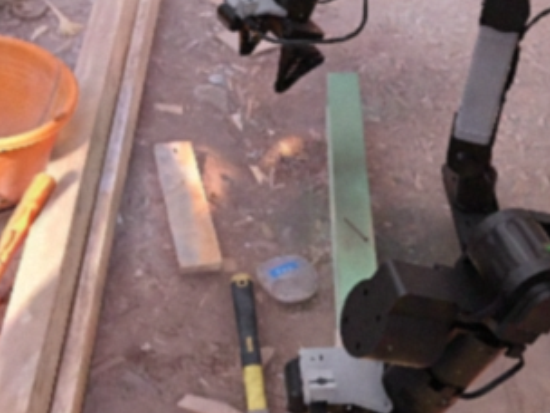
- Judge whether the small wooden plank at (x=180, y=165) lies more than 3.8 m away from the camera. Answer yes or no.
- No
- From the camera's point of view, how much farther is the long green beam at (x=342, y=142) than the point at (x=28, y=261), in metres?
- 0.23 m
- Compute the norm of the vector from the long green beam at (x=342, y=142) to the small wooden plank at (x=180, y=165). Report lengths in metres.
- 0.25 m
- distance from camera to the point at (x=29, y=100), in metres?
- 1.56 m
